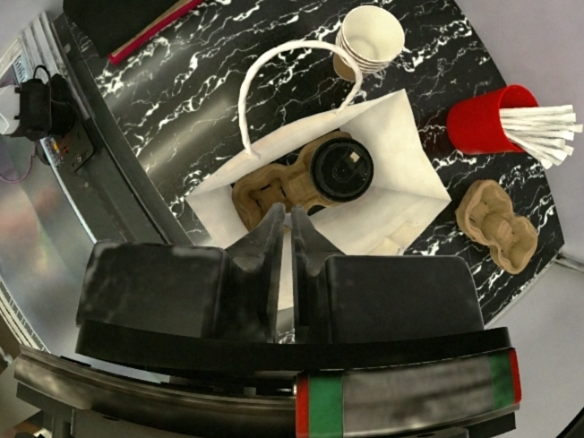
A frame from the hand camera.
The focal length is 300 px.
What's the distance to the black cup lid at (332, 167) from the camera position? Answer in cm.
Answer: It's 39.0cm away.
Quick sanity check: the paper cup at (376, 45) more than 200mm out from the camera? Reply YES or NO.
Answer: YES.
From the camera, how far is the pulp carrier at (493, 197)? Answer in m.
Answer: About 0.470m from the camera.
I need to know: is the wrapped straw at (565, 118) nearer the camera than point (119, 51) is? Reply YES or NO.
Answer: YES.
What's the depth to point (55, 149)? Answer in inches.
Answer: Estimated at 18.3in.
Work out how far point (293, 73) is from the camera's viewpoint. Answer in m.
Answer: Looks like 0.474m.
